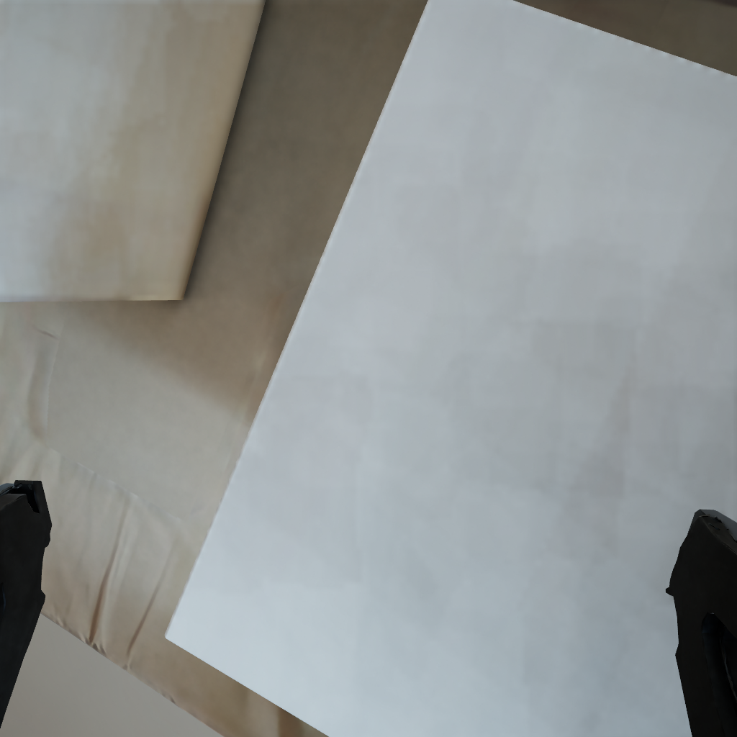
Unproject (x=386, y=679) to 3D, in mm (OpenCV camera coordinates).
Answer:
(6, 100, 223)

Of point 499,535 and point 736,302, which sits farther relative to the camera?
point 499,535

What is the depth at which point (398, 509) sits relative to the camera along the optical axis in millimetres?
217

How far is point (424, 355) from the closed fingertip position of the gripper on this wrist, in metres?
0.116

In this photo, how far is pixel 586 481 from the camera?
7.89 inches

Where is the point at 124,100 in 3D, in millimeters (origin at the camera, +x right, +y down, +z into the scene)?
(-122, -134, 348)

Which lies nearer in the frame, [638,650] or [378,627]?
[638,650]

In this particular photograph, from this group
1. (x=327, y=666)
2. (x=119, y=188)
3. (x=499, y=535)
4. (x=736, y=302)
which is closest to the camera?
(x=736, y=302)

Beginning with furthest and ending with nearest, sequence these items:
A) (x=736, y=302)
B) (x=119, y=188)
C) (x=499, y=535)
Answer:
(x=119, y=188)
(x=499, y=535)
(x=736, y=302)

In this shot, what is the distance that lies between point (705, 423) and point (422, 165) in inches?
4.25

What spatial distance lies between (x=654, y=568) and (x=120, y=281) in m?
0.319

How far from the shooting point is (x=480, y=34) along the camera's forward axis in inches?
7.80

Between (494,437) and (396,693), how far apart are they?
0.293ft

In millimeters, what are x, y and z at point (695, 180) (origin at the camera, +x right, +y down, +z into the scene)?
(87, -50, 186)

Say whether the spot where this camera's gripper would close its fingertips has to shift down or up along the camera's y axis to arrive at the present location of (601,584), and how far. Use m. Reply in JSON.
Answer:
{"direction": "down", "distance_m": 0.039}

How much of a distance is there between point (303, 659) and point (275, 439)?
74 millimetres

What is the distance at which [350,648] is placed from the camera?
0.226 meters

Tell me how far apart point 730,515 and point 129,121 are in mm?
324

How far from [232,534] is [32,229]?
182 mm

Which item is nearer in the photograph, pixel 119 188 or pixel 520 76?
pixel 520 76

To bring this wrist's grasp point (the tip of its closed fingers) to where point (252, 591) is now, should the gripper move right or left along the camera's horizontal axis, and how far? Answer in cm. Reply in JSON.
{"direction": "left", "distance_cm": 3.7}

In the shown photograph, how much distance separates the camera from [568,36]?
19.2 centimetres

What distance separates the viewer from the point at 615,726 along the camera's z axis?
0.204 meters

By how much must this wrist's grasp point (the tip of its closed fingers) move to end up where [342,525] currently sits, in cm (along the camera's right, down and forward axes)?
(-0.7, 2.7, 12.4)

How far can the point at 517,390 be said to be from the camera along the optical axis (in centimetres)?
20.4

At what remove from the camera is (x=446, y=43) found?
20.1 cm

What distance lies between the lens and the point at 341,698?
0.229 m
